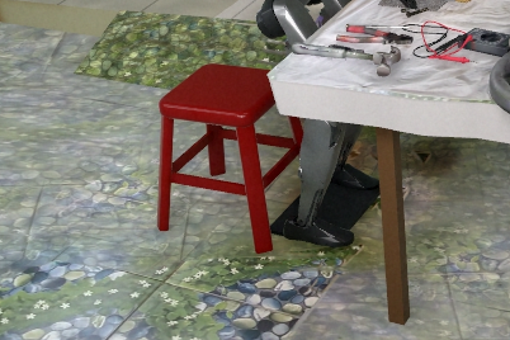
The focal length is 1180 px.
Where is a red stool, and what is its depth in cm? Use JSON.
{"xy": [216, 107], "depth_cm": 317.1}
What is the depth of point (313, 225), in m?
3.227
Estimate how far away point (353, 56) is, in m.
2.672
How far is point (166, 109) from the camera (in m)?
3.237
